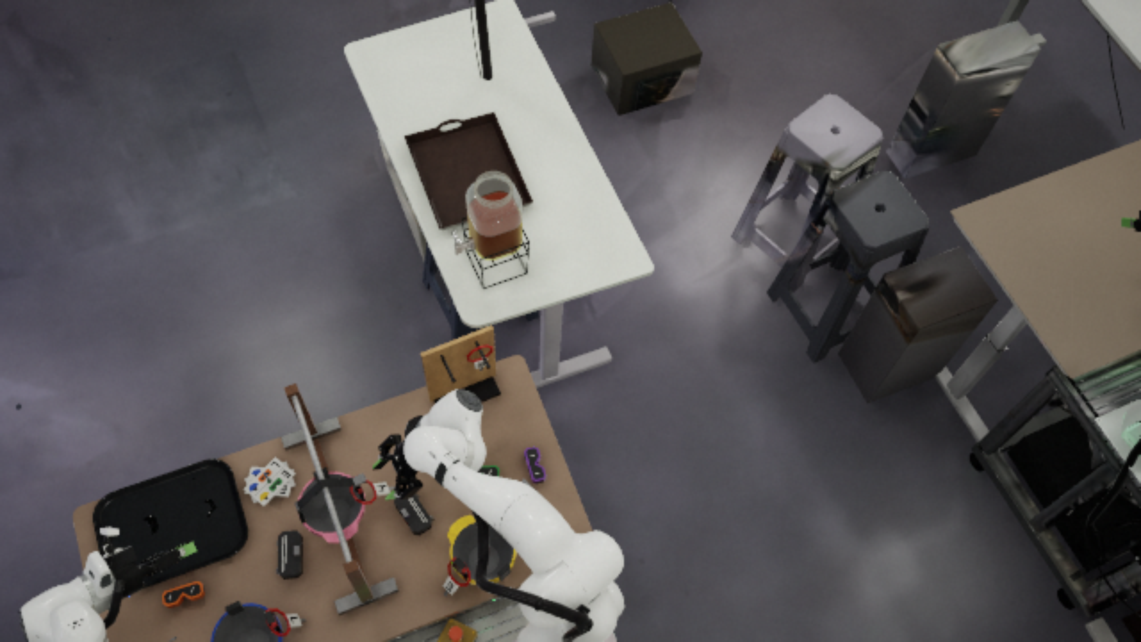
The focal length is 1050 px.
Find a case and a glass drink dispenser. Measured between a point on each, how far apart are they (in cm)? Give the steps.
Case: at (293, 541), depth ≈ 257.2 cm
Glass drink dispenser: at (503, 218), depth ≈ 269.5 cm
Gap across the image ≈ 94.6 cm
Depth gap = 269.5 - 257.2 = 12.3 cm
Total distance = √(gap across the image² + depth gap²) = √(94.6² + 12.3²) = 95.4 cm
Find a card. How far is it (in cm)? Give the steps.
Pixel: (262, 491)
Opposite edges: (254, 497), (285, 464)
Span in pixels = √((285 - 254)² + (497 - 464)²) = 45 px
Actual span ≈ 10.9 cm
Depth = focal length × actual span / span in pixels = 1050 × 10.9 / 45 = 254.3 cm
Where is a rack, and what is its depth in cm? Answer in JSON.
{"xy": [344, 607], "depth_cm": 251.2}
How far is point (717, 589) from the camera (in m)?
3.476
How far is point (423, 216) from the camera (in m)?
3.064
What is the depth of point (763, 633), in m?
3.413
